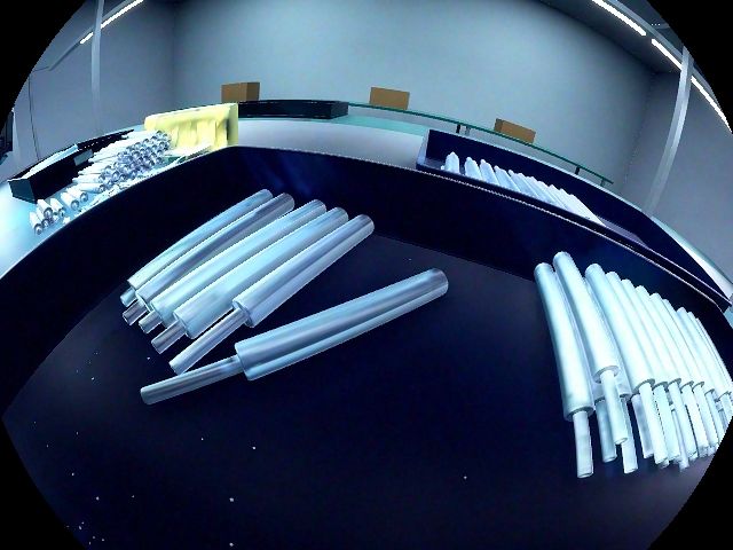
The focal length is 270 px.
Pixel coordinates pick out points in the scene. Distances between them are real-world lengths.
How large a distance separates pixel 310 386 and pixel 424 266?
106 mm

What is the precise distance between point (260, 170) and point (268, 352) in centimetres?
16.4

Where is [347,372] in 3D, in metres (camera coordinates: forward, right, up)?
(0.105, -0.008, -0.040)

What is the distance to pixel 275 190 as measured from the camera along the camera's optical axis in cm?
20.5

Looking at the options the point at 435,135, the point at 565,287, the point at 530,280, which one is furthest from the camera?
the point at 435,135

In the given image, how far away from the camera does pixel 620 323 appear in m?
0.106

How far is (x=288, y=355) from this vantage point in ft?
0.313

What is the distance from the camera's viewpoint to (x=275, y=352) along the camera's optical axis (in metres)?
0.093

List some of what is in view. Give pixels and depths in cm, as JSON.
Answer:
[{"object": "long whitish cylinder", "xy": [308, 267], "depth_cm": 13.6}]

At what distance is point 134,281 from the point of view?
0.347ft

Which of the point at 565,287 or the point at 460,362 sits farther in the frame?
the point at 565,287

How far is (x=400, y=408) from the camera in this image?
95 millimetres

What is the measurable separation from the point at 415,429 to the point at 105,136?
97.8 centimetres

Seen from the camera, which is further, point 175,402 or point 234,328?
point 234,328

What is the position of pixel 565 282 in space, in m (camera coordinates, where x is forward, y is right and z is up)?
(0.140, 0.126, -0.005)

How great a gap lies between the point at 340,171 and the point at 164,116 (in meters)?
0.460

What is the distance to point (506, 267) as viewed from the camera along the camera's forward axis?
18.0cm

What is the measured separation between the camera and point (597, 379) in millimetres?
87
